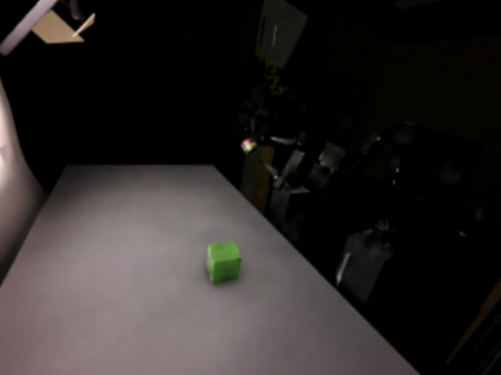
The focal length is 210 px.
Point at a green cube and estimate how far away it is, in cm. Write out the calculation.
Position in the image: (220, 269)
Edge pixels: (221, 242), (226, 280)
Span in the image = sqrt((226 - 221)^2 + (280 - 242)^2) = 38 px
Actual span: about 8.3 cm
Depth = focal length * actual span / span in the image = 210 * 8.3 / 38 = 45.9 cm
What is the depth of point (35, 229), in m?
0.517
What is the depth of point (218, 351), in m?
0.346
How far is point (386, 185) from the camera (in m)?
0.689
